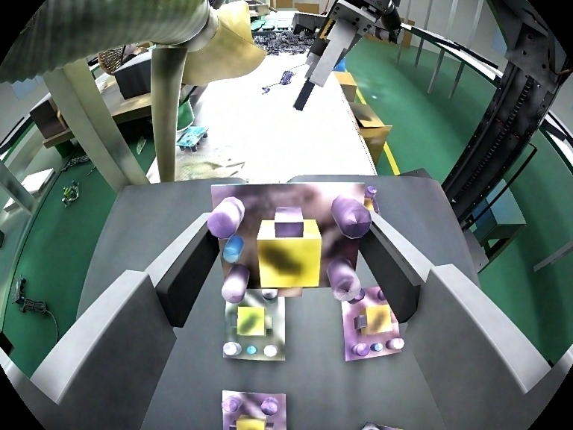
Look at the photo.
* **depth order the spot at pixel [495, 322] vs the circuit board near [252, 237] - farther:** circuit board near [252, 237]
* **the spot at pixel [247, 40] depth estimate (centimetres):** 23.6
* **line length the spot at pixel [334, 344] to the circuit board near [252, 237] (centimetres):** 10.8
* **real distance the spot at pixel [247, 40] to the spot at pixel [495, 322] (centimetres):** 34.5
